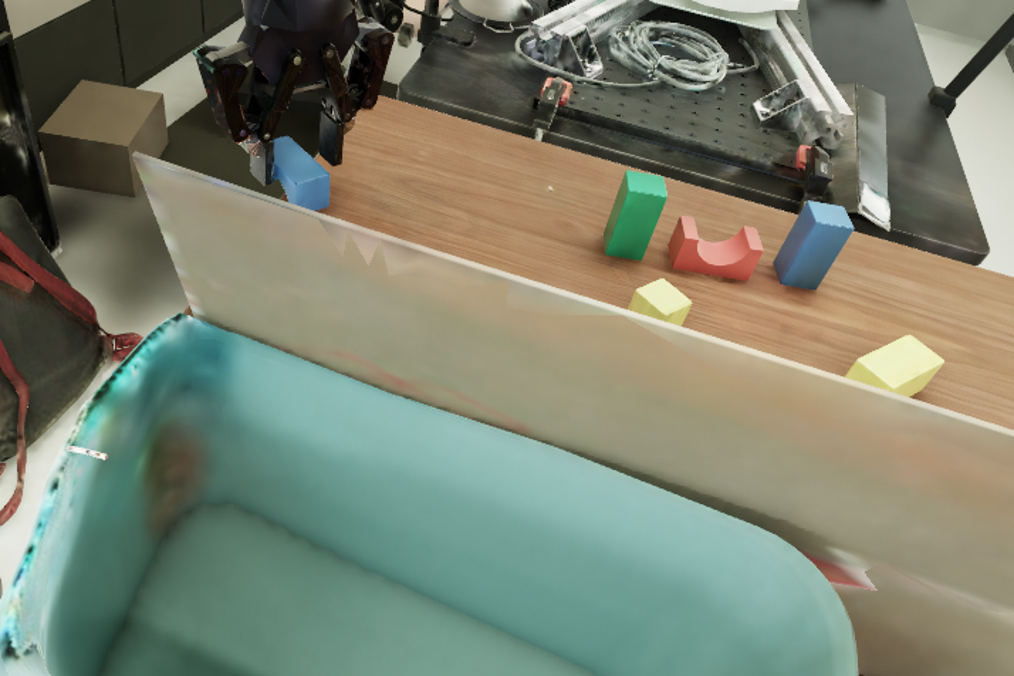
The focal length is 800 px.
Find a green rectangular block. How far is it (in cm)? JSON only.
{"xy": [629, 232], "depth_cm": 59.7}
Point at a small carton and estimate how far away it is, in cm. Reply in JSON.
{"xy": [100, 151], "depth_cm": 171.7}
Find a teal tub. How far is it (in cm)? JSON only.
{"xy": [235, 580], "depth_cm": 53.2}
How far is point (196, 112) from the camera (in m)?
2.082
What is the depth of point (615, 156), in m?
0.805
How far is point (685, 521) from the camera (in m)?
0.417
